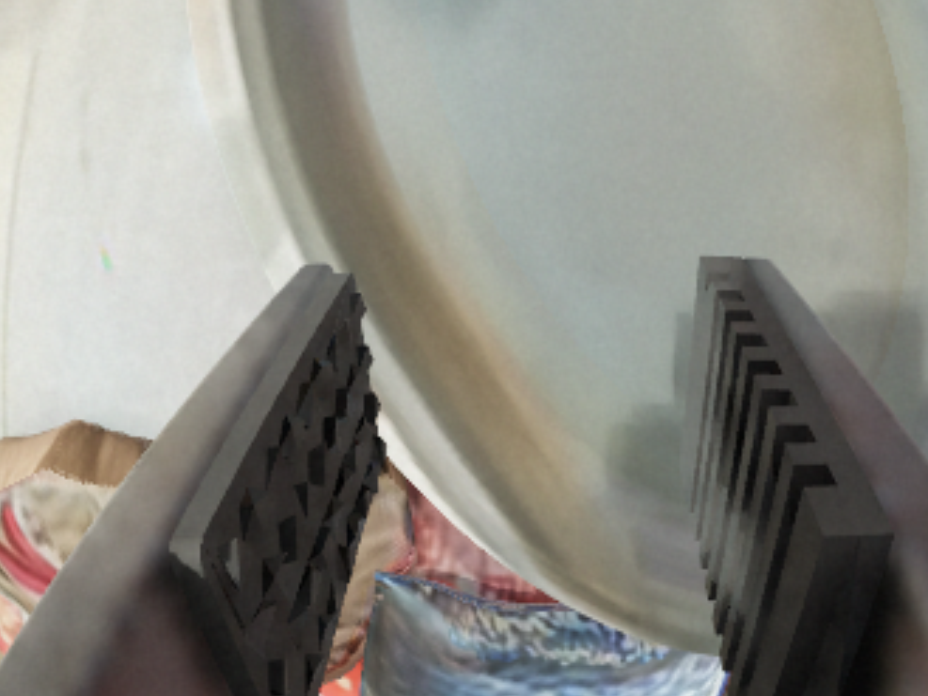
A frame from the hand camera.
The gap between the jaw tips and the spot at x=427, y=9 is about 15.7 centimeters.
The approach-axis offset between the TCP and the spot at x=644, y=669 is 8.6 centimeters.
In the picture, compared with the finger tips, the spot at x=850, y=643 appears lower.
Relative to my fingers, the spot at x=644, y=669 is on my right.
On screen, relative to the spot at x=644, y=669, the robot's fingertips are higher.
